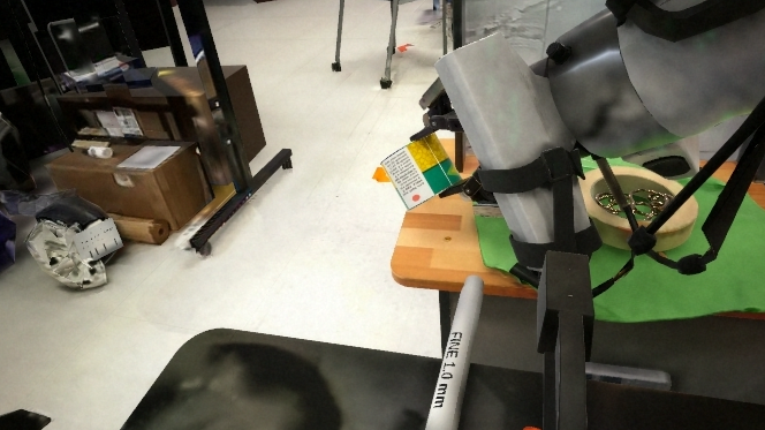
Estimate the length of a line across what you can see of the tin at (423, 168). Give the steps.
Real span ≈ 6.3 cm
Opposite edges: (392, 186), (448, 154)
Span in the image = √((448 - 392)² + (186 - 154)²) = 64 px
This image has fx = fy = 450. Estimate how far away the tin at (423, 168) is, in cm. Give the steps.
Depth = focal length · real span / span in the image = 450 · 6.3 / 64 = 44.3 cm
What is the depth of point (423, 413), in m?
0.185
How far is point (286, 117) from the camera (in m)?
2.328
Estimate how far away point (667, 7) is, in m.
0.190
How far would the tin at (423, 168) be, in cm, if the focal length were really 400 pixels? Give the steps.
Depth = focal length · real span / span in the image = 400 · 6.3 / 64 = 39.4 cm
